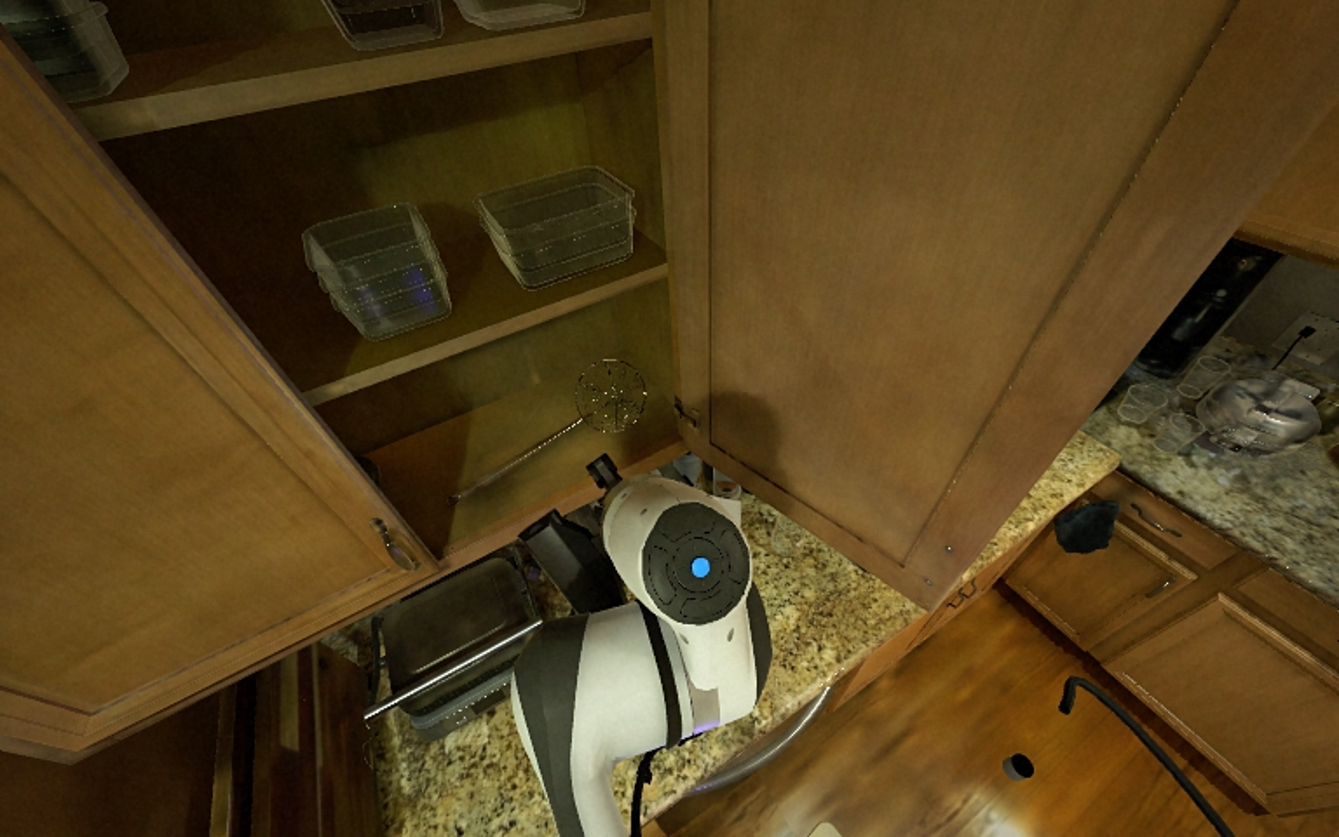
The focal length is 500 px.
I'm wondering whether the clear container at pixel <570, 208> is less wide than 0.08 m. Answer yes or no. no
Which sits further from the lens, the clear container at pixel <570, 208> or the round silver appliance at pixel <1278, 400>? the round silver appliance
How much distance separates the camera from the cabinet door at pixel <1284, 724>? 1.35 m
